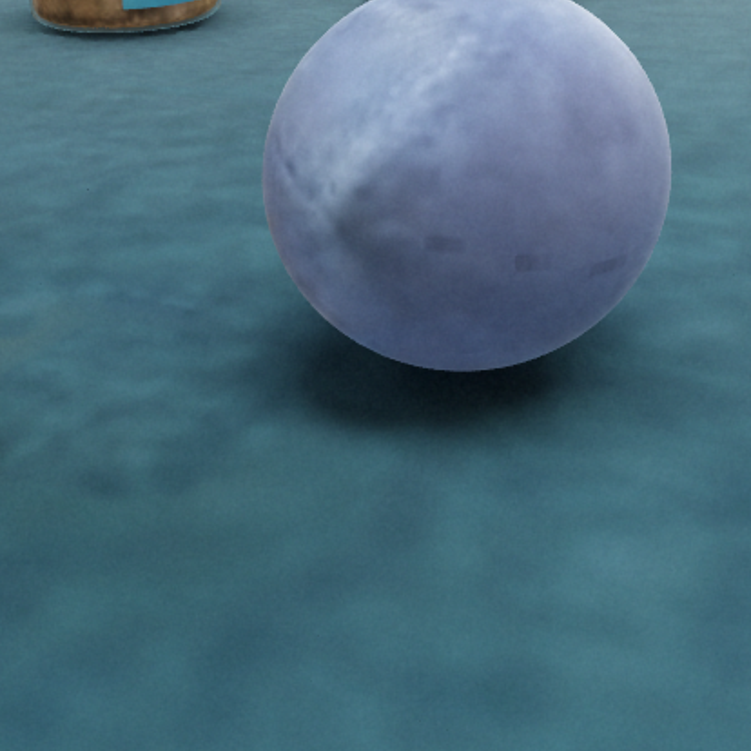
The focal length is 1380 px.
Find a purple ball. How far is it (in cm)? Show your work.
Pixel: (490, 220)
Opposite edges: (323, 316), (610, 29)
Apparent size = √((610 − 323)² + (316 − 29)²) = 406 px
Physical size ≈ 5.9 cm
Depth = focal length × physical size ÷ apparent size = 1380 × 5.9 ÷ 406 = 20.1 cm
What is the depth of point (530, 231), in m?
0.188
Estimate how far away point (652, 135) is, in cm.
19.9
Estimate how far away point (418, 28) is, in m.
0.196
